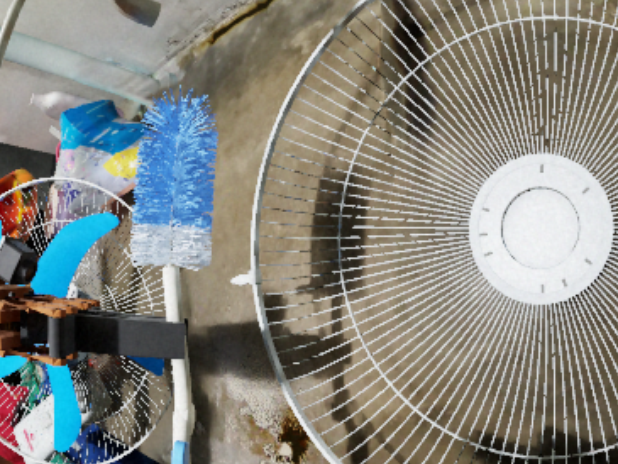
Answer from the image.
What's the distance to the surface at (26,90) from the camera position (m)? Format: JSON Answer: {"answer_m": 0.618}
Estimate depth: the surface at (303,447). Use m. Format: JSON Answer: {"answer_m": 0.361}
Based on this photo, what's the distance between the surface at (562,283) and the surface at (227,90) (m)? Format: JSON Answer: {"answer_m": 0.455}
is the surface at (261,226) closer than 0.3 m to the camera
Format: JSON Answer: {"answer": false}
